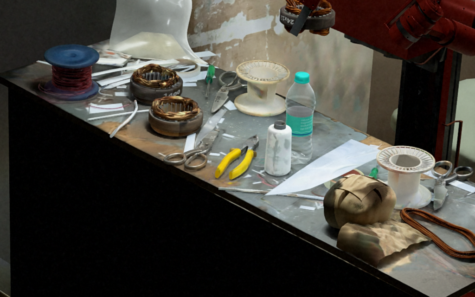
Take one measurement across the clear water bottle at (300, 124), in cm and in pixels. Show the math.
Actual span: about 19.8 cm
Edges: (300, 84), (300, 163)
Span in the image = 163 - 84 = 79 px
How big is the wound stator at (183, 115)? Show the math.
Actual span: about 13.5 cm
Edges: (148, 114), (203, 117)
Span in the image = sqrt((203 - 148)^2 + (117 - 114)^2) = 55 px
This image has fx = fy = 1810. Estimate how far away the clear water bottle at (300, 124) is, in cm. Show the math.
Depth = focal length * actual span / span in the image = 1810 * 19.8 / 79 = 453.6 cm
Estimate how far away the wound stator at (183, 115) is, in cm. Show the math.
Depth = focal length * actual span / span in the image = 1810 * 13.5 / 55 = 444.3 cm
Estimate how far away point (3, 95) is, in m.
5.674
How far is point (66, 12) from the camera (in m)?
5.312
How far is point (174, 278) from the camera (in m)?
4.458
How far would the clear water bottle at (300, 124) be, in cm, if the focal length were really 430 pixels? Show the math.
Depth = focal length * actual span / span in the image = 430 * 19.8 / 79 = 107.8 cm
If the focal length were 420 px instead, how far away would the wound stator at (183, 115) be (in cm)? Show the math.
Depth = focal length * actual span / span in the image = 420 * 13.5 / 55 = 103.1 cm
